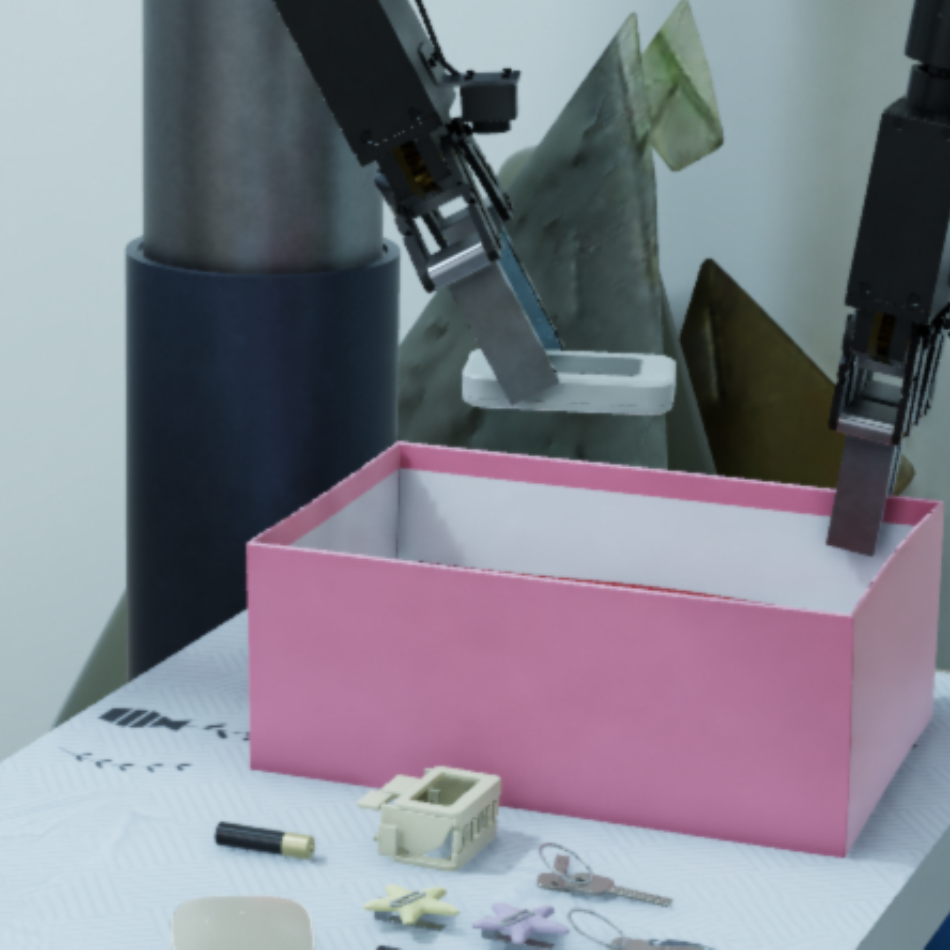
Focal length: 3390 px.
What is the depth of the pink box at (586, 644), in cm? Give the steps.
Actual size ≈ 32.5 cm
Endpoints: (248, 607), (934, 684)
Size in the image = √((934 − 248)² + (684 − 607)²) = 690 px
Distance = focal length × actual size / size in the image = 3390 × 32.5 / 690 = 159.7 cm
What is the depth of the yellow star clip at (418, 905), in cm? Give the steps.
Actual size ≈ 3.4 cm
Endpoints: (378, 898), (459, 913)
Size in the image = √((459 − 378)² + (913 − 898)²) = 82 px
Distance = focal length × actual size / size in the image = 3390 × 3.4 / 82 = 140.6 cm
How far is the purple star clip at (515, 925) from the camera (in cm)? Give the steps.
Actual size ≈ 3.9 cm
Endpoints: (471, 923), (568, 928)
Size in the image = √((568 − 471)² + (928 − 923)²) = 97 px
Distance = focal length × actual size / size in the image = 3390 × 3.9 / 97 = 136.3 cm
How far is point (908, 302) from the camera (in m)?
1.56
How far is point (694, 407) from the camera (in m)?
2.55
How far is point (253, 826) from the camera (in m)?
1.47
